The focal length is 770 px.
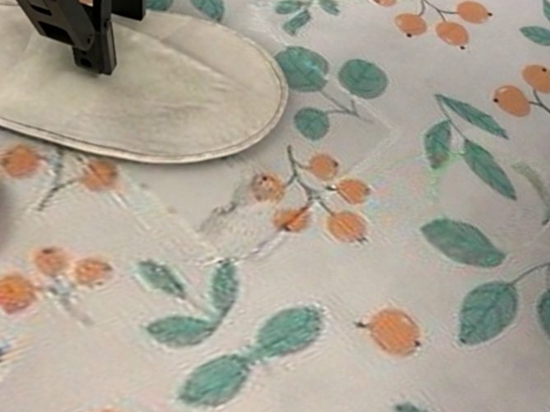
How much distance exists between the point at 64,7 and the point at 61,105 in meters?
0.091

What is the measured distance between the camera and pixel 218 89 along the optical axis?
431mm

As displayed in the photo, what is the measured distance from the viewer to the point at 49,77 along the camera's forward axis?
0.430 meters

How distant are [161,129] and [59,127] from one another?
0.054 metres

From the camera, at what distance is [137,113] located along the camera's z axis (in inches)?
16.71

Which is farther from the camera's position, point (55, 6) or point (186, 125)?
point (186, 125)

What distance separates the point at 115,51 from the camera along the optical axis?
0.434 metres

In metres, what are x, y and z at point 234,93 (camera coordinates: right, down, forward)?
(-0.023, -0.063, 0.432)

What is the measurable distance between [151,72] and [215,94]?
0.038 m

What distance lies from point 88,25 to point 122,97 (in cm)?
6.1

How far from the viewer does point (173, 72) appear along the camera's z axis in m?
0.432

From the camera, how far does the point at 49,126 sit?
413 millimetres

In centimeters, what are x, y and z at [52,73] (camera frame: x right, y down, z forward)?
(-12.4, -7.4, 43.2)

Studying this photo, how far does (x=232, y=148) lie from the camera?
16.47 inches

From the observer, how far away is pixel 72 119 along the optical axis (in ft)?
1.371

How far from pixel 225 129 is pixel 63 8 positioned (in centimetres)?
11.5

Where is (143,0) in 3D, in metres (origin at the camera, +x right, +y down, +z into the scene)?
(-0.075, -0.117, 0.441)

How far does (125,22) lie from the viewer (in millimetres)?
443
